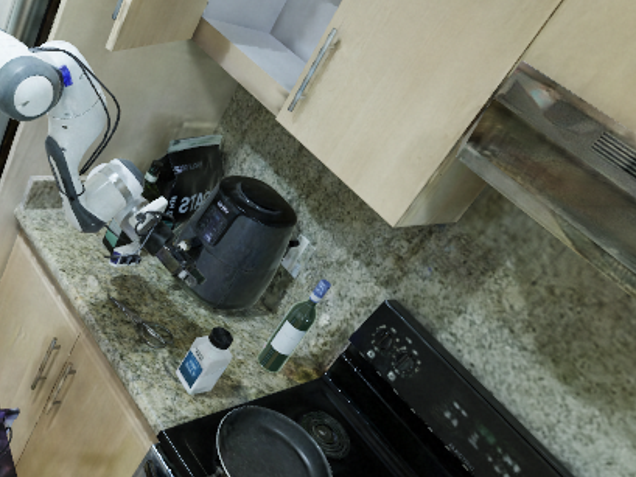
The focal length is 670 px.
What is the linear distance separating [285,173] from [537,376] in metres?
0.86

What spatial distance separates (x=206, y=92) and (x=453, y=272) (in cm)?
89.5

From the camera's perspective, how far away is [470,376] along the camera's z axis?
1643 mm

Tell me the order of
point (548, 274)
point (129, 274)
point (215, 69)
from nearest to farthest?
point (548, 274), point (129, 274), point (215, 69)

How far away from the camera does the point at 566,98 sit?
1.23 metres

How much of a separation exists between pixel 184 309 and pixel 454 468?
786 mm

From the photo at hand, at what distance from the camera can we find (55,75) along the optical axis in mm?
1011

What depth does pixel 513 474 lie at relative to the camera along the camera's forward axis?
1.54 meters

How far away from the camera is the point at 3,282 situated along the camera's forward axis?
1.90 meters

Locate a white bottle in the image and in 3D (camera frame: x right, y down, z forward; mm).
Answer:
(192, 369), at (-301, 311, 1552)

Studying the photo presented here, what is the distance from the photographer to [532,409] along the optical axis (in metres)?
1.60

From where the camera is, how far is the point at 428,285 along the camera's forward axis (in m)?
1.73

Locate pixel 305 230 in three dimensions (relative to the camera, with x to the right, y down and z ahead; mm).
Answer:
(-42, -22, 1941)

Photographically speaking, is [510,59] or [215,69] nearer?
[510,59]

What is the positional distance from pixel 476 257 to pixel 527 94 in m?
0.49

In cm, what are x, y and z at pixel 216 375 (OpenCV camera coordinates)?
(-24.4, 32.8, 157.3)

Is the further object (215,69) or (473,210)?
(215,69)

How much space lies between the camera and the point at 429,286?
1.73 meters
